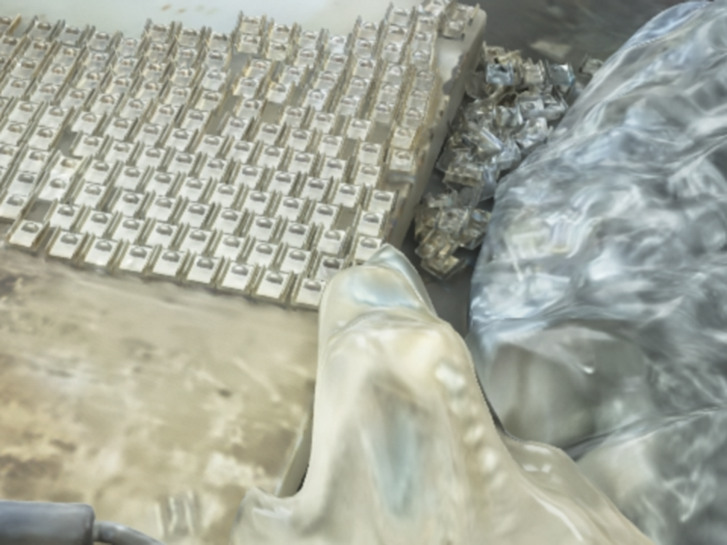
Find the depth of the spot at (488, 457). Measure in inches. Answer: The spot at (488, 457) sits about 20.9 in away.
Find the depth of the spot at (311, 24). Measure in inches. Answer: The spot at (311, 24) sits about 30.7 in away.
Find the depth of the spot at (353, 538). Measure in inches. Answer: The spot at (353, 538) sits about 20.5 in away.
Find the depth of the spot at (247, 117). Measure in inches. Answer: The spot at (247, 117) sits about 28.1 in away.
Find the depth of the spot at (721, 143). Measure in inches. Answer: The spot at (721, 143) sits about 28.0 in away.
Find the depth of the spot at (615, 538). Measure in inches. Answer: The spot at (615, 538) sits about 20.8 in away.
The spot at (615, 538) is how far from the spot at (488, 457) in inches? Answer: Somewhere around 1.9 in.
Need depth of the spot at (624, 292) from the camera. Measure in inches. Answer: Its depth is about 25.3 in.
